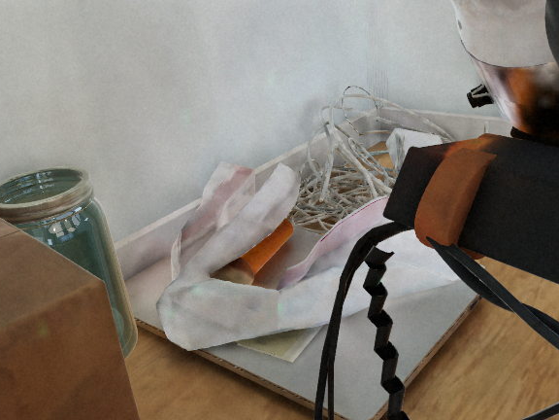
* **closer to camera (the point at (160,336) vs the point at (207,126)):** the point at (160,336)
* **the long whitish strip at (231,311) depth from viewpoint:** 53.4 cm
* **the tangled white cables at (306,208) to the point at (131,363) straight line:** 31.9 cm
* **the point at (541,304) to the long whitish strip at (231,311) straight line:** 28.0 cm
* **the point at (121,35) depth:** 61.5 cm
